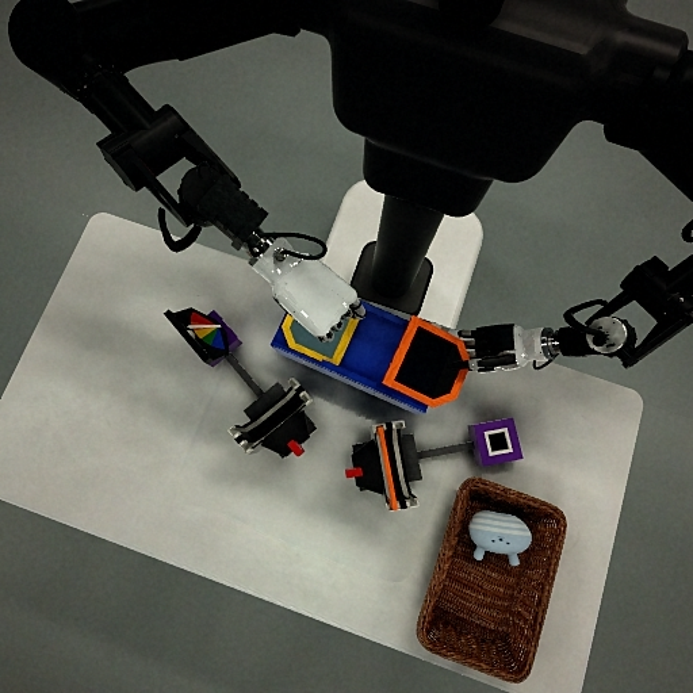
Q: Depth reading at the brown basket at column 425, row 620?
A: 775mm.
Q: Say which is nearer to the lens: pixel column 665, row 198 or pixel column 382, row 345.
A: Pixel column 382, row 345.
Q: Say the depth of pixel column 325, row 485.
A: 876mm.
Q: Depth of pixel column 191, row 632 from the viewer?
A: 1530mm.
Q: Depth comparison between pixel column 496, row 470 and the stand at column 290, row 425: which is farther?
A: Pixel column 496, row 470.
Q: Looking at this photo, would you say the blue toy at column 498, row 531 is nearer to the camera than pixel column 601, row 376? (Y/N)
A: Y.
Q: From where this photo was taken, how far away is pixel column 144, row 205?
A: 1830mm.
